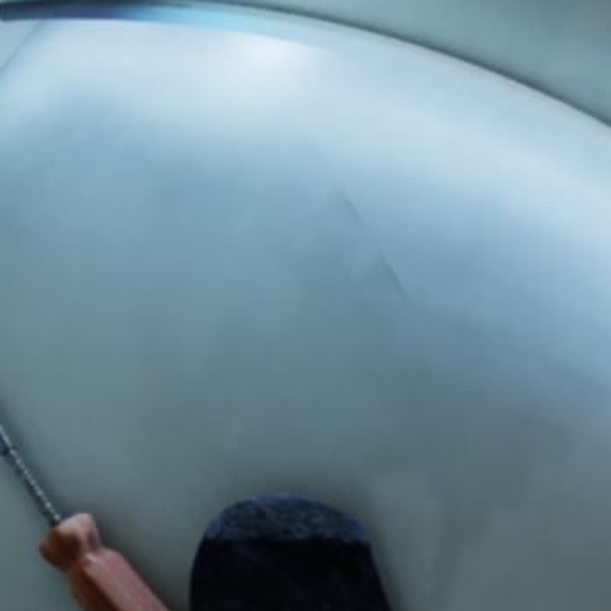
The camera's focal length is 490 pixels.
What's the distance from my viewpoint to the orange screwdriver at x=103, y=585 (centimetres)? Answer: About 16.2 cm
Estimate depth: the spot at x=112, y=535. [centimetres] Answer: About 19.5 cm
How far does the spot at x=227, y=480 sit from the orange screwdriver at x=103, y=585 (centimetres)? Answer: About 7.1 cm
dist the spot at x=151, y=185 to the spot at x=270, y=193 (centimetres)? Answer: About 6.6 cm
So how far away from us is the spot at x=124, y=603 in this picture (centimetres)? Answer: About 16.0 cm
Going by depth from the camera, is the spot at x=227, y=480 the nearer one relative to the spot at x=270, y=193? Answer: Yes
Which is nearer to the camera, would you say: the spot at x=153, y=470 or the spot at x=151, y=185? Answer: The spot at x=153, y=470
